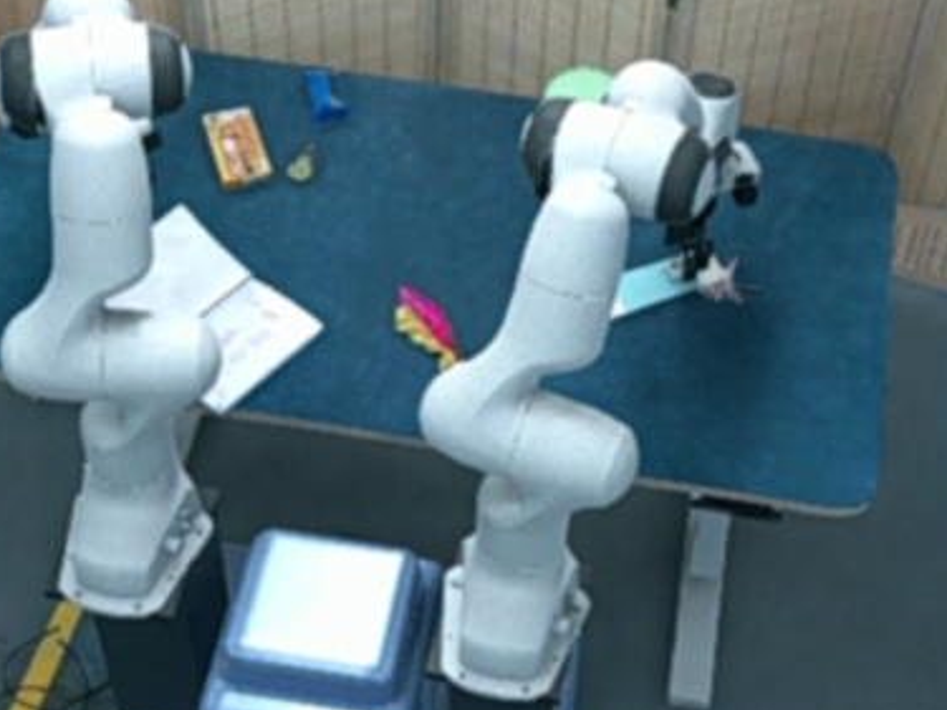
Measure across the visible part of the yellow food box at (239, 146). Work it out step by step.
Actual size ~ 7.8 cm
Edges: (212, 156), (259, 140)
Apparent size = sqrt((259 - 212)**2 + (156 - 140)**2) = 50 px
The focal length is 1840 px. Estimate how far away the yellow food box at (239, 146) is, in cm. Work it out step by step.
Depth = focal length * actual size / apparent size = 1840 * 7.8 / 50 = 287.0 cm
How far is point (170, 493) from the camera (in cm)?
231.4
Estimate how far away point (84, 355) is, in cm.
209.8
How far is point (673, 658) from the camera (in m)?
3.130
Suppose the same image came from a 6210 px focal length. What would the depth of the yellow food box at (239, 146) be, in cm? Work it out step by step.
Depth = focal length * actual size / apparent size = 6210 * 7.8 / 50 = 968.8 cm
